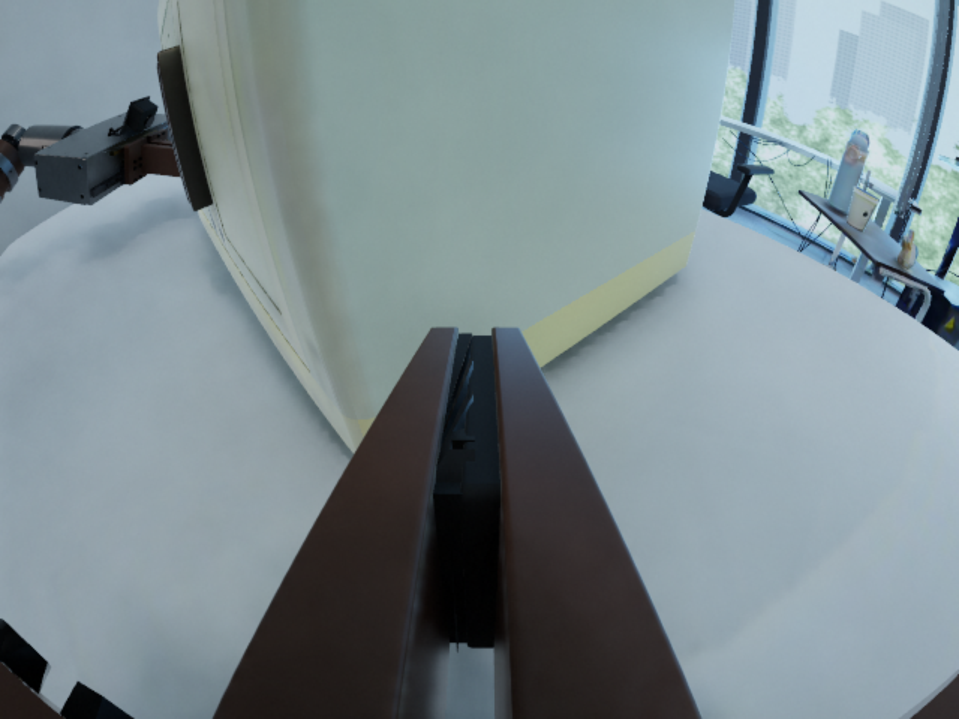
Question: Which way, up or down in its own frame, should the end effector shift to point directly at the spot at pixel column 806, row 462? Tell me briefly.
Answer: You'd move down.

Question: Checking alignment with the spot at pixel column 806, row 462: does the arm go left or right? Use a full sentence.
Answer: Relative to the gripper, the spot at pixel column 806, row 462 is on the right.

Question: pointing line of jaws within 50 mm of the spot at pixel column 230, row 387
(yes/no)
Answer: no

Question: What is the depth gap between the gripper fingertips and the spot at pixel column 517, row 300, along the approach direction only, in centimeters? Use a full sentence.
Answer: Moving straight along its axis, the tool tip reaches the level of the spot at pixel column 517, row 300 after 4.9 cm.

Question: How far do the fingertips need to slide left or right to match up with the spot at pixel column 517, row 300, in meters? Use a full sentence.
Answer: The horizontal offset in the image from the tool tip to the spot at pixel column 517, row 300 is 0.011 m right.

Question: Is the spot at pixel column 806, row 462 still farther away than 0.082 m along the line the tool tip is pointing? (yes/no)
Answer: no

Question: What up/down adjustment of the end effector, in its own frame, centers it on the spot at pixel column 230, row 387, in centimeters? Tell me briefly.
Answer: It's 3.3 cm down.

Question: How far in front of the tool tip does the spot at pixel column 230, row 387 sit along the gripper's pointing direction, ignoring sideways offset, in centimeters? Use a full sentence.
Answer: Along the gripper's pointing direction, the spot at pixel column 230, row 387 lies ahead of the fingertips by 7.1 cm.

